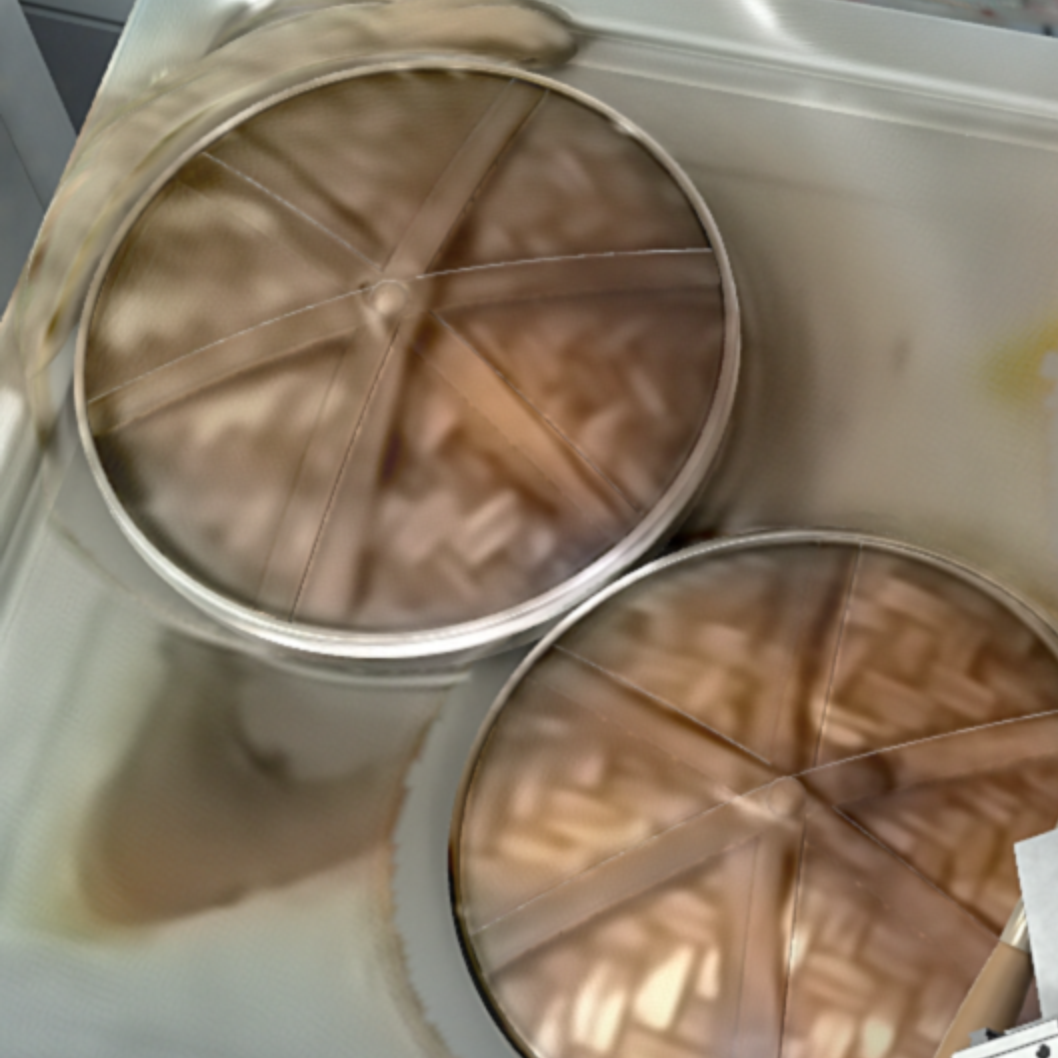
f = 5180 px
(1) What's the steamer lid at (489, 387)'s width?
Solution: 0.29 metres.
